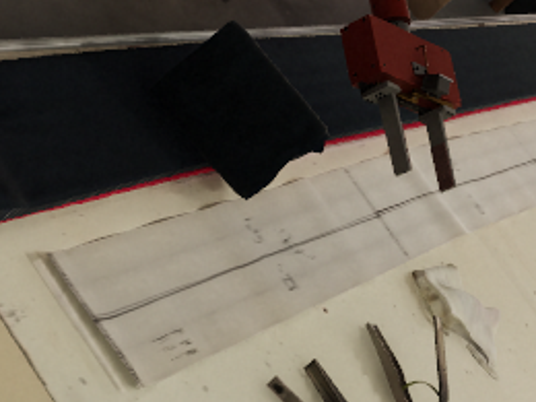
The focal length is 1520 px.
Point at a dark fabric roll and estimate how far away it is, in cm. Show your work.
Position in the image: (229, 83)
Opposite edges: (190, 53), (284, 164)
Span in pixels = sqrt((284 - 190)^2 + (164 - 53)^2) = 145 px
Physical span: about 15.6 cm
Distance from the camera = focal length * physical span / span in pixels = 1520 * 15.6 / 145 = 163.5 cm
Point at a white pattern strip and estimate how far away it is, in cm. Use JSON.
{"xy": [180, 304], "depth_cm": 152.9}
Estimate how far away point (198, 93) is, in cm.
162.5
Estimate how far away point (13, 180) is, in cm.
139.9
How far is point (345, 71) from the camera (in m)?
2.192
